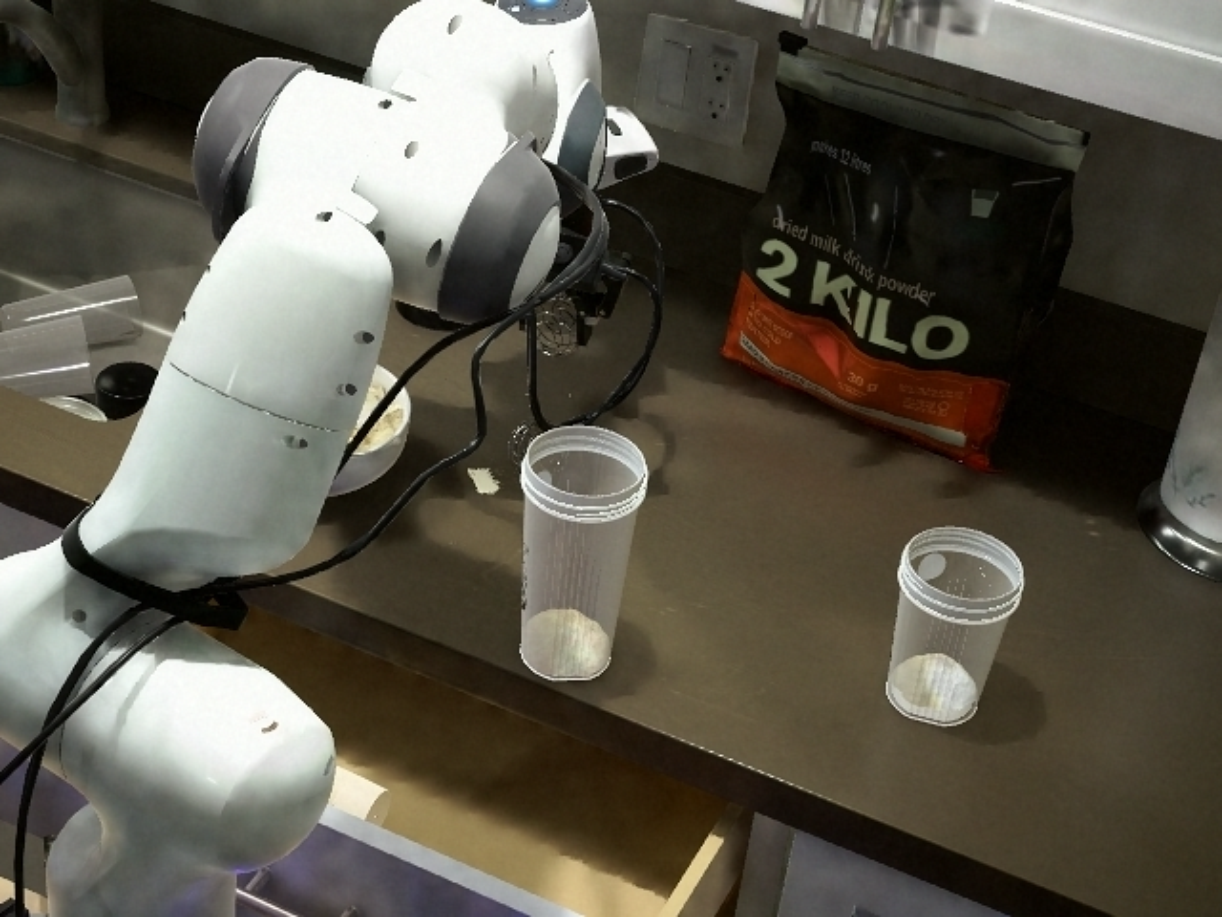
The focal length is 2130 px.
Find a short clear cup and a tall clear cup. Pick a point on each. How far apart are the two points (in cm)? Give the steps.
Short clear cup: pixel (936, 682), depth ≈ 160.1 cm
Tall clear cup: pixel (579, 553), depth ≈ 154.4 cm
Difference in the image plane ≈ 28.6 cm
Depth difference = 160.1 − 154.4 = 5.7 cm
Total distance = √(difference in the image plane² + depth difference²) = √(28.6² + 5.7²) = 29.2 cm
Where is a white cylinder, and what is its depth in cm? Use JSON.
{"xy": [1196, 558], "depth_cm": 181.5}
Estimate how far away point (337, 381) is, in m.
1.135
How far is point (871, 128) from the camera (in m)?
1.826
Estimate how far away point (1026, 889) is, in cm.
151.1
